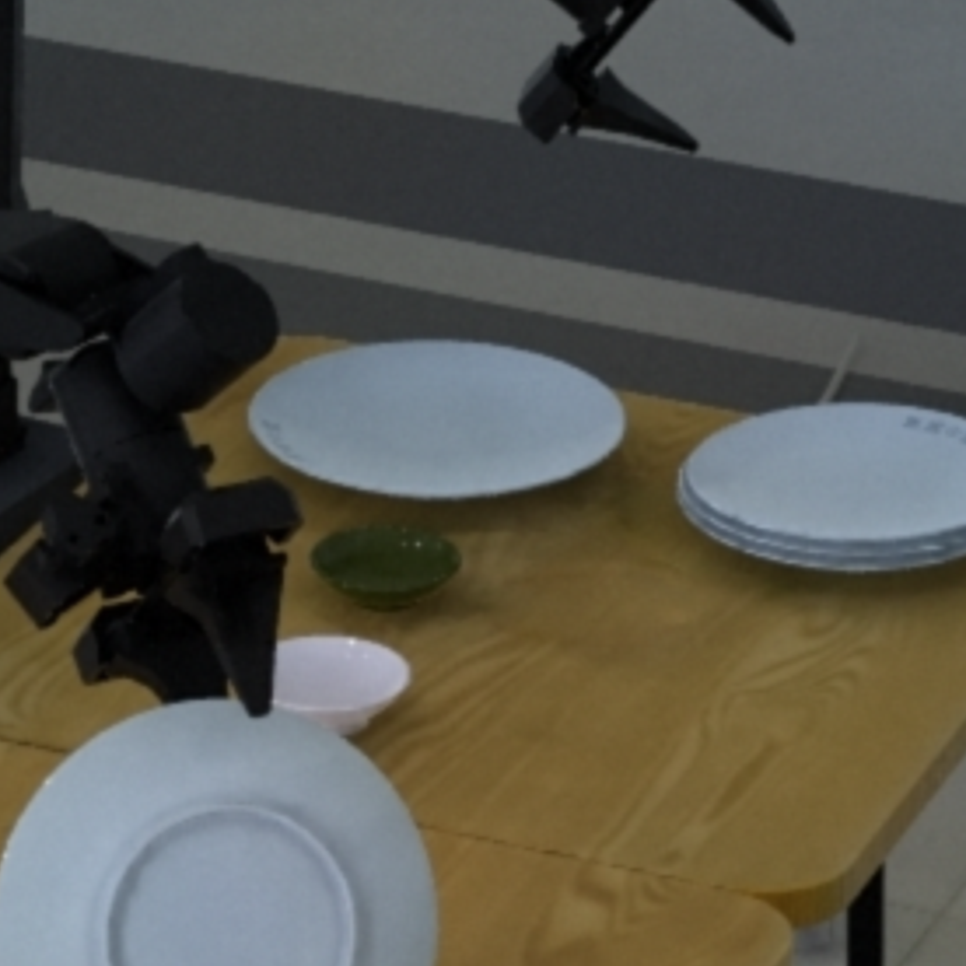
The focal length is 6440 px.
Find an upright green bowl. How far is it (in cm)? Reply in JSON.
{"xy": [397, 554], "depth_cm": 381.8}
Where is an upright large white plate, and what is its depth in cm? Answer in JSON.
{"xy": [421, 390], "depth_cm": 403.3}
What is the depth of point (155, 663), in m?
3.211
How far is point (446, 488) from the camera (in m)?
3.898
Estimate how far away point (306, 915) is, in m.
3.205
